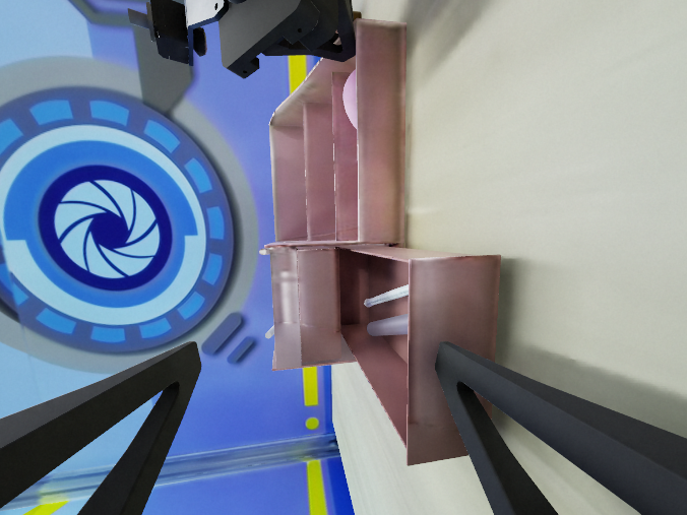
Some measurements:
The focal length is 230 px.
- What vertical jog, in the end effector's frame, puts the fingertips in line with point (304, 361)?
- Go 7.2 centimetres down.
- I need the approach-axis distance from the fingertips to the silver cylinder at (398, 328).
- Around 5.8 centimetres forward.
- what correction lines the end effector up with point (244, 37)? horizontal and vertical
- Just 4.0 centimetres left and 14.0 centimetres up.
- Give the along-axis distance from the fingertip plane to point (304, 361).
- Point (304, 361) is 7.2 centimetres ahead.
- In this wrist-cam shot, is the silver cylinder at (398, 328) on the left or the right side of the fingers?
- Right, judging by the image.
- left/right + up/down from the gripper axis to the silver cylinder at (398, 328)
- Move 5.6 centimetres right and 3.0 centimetres down.
